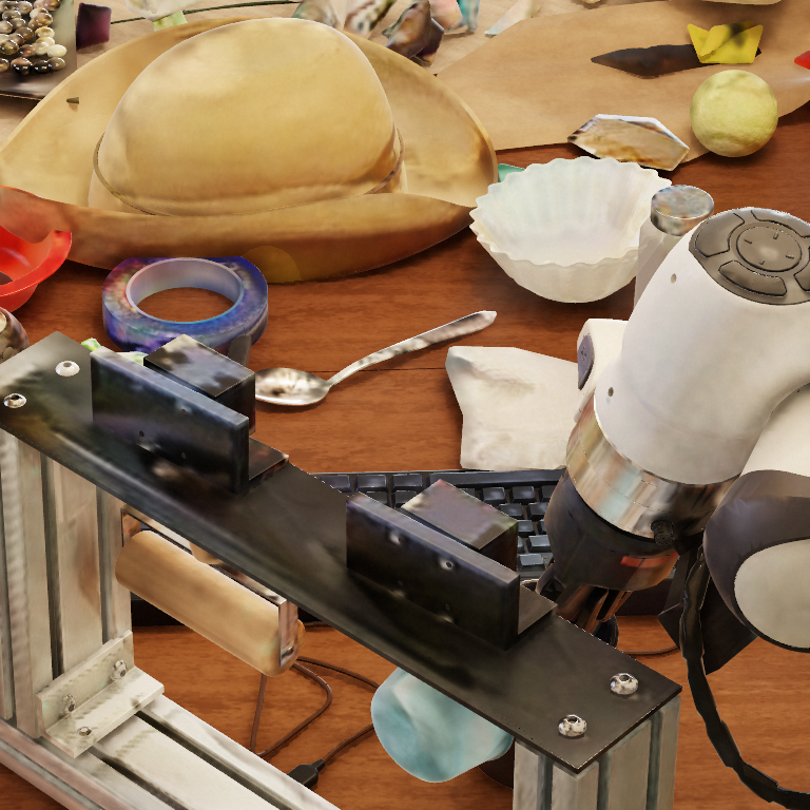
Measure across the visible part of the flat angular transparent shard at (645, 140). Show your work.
Real size ≈ 8.5 cm
Endpoints: (578, 128), (689, 149)
Size in pixels = √((689 - 578)² + (149 - 128)²) = 113 px
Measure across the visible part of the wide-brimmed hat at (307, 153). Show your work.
Real size ≈ 35.9 cm
Endpoints: (17, 126), (497, 171)
Size in pixels = √((497 - 17)² + (171 - 126)²) = 482 px
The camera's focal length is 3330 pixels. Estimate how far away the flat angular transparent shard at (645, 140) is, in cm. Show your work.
Distance = focal length × real size / size in pixels = 3330 × 8.5 / 113 = 250.5 cm
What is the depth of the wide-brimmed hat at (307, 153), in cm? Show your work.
Distance = focal length × real size / size in pixels = 3330 × 35.9 / 482 = 248.0 cm
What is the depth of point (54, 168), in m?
2.458
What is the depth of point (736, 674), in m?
2.011
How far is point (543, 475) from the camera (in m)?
2.140
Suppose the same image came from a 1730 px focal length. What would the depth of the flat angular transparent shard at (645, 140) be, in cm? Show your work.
Distance = focal length × real size / size in pixels = 1730 × 8.5 / 113 = 130.1 cm
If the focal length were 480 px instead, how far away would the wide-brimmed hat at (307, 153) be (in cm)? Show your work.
Distance = focal length × real size / size in pixels = 480 × 35.9 / 482 = 35.8 cm
